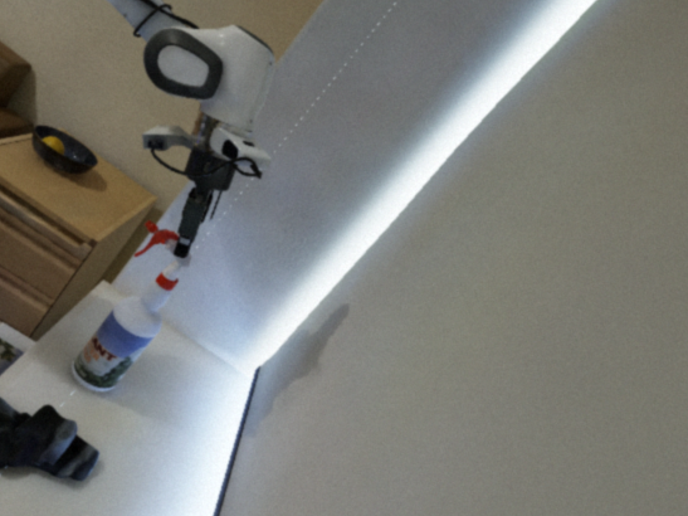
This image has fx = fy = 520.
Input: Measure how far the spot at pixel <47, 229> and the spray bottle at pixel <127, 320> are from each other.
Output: Best guess: 66.9 cm.
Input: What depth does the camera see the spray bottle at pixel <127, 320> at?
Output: The camera is 86.1 cm from the spray bottle at pixel <127, 320>.
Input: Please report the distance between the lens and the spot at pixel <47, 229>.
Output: Depth: 135.4 cm.
